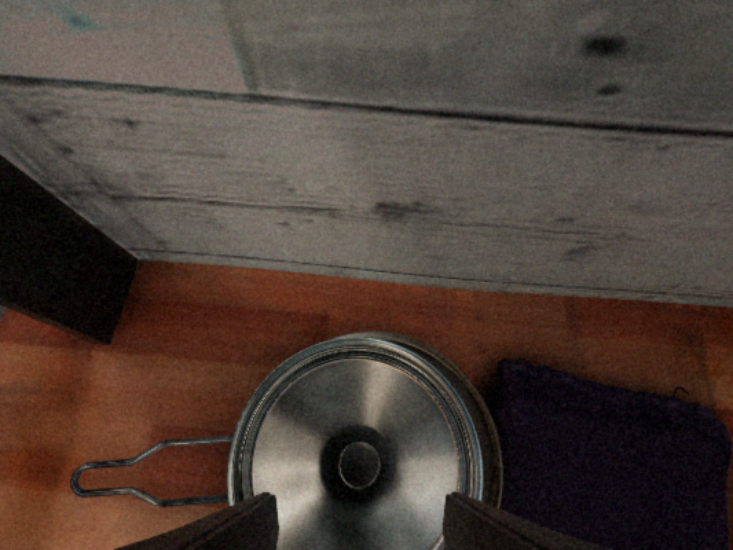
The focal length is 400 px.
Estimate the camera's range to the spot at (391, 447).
Somewhere near 15.1 cm.
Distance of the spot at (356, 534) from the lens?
Its depth is about 14.2 cm.
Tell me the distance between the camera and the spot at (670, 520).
Its depth is about 16.2 cm.
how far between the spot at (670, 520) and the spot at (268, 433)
It's about 16.2 cm.
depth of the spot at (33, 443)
Depth: 17.7 cm.
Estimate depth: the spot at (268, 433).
15.3 cm or so.
